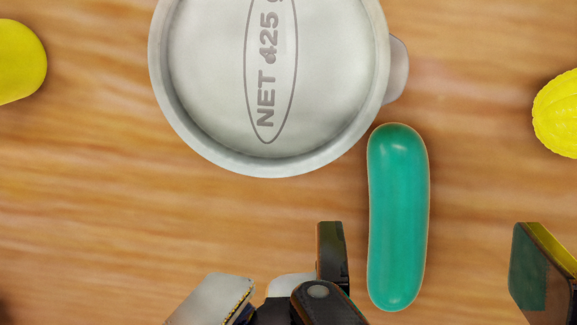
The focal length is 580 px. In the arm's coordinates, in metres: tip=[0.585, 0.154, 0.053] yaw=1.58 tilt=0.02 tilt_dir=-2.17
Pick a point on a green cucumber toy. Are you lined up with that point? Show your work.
Green cucumber toy: at (391, 257)
Going straight down, the gripper lands at: (406, 202)
Error right in the picture ~ -0.005 m
Error up in the picture ~ -0.022 m
Picture right, in the arm's axes = (cos(yaw), sin(yaw)) = (cos(1.58), sin(1.58)) = (-0.009, 1.000)
Picture up, in the arm's axes = (-sin(yaw), cos(yaw)) = (-1.000, -0.009)
Move = error right * picture right + error up * picture up = -0.005 * (-0.009, 1.000) + (-0.022) * (-1.000, -0.009) = (0.022, -0.005) m
Goal = tip + move = (0.585, 0.154) + (0.022, -0.005) = (0.607, 0.149) m
Distance to move = sqrt(0.022**2 + (-0.005)**2) = 0.023 m
Lined up (within 0.02 m)? 0.023 >= 0.02, so no
